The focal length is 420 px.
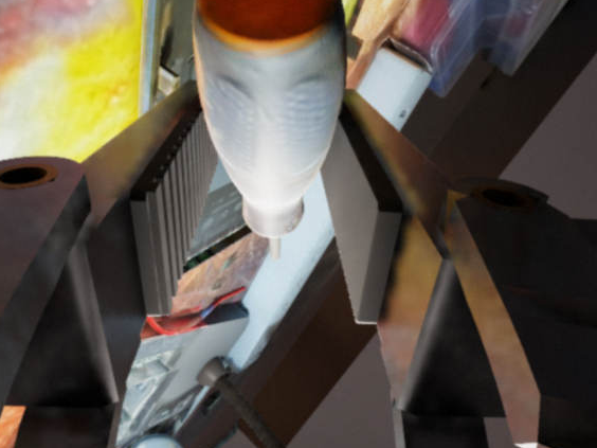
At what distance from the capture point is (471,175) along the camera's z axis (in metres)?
0.726

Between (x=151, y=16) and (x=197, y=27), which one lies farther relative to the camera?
(x=151, y=16)

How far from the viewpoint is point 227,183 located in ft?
0.735

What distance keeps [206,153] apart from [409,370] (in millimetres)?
64

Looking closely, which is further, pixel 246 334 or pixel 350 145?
pixel 246 334

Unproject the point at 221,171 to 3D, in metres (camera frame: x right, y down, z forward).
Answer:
(-0.039, -0.027, 0.212)

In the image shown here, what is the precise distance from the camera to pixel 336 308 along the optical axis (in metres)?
0.823

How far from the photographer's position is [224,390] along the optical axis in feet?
1.149

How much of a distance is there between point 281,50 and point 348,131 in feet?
0.068

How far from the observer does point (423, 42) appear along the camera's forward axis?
0.267m

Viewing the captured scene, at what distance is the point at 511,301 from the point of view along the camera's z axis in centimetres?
2.8

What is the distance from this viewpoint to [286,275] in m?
0.349

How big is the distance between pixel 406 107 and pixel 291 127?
0.240 m

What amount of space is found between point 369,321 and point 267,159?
41mm

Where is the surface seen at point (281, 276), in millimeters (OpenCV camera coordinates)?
(-15, 45, 352)

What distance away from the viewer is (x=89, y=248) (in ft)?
0.127

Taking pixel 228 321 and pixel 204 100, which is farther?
pixel 228 321

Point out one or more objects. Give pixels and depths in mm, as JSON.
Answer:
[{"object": "organizer box", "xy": [527, 4], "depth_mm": 265}, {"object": "red wire", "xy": [229, 294], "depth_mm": 336}]
